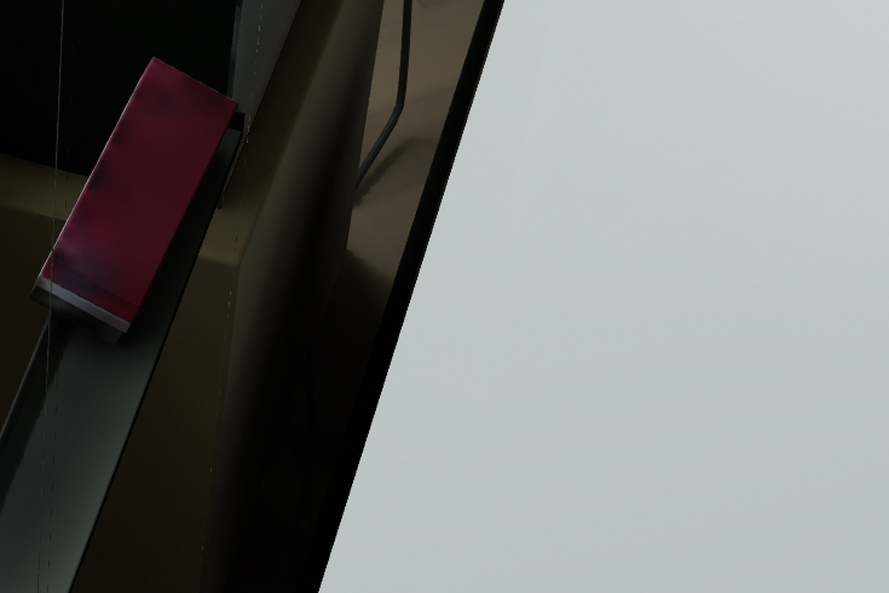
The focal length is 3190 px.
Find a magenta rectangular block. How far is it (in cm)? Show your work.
Pixel: (169, 116)
Edges: (89, 177), (181, 224)
Size in the image = √((181 − 89)² + (224 − 177)²) = 103 px
Physical size ≈ 4.4 cm
Depth = focal length × physical size ÷ size in the image = 3190 × 4.4 ÷ 103 = 136.3 cm
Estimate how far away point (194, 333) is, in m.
2.066
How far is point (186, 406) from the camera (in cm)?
212.1
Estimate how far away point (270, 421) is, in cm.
240.5
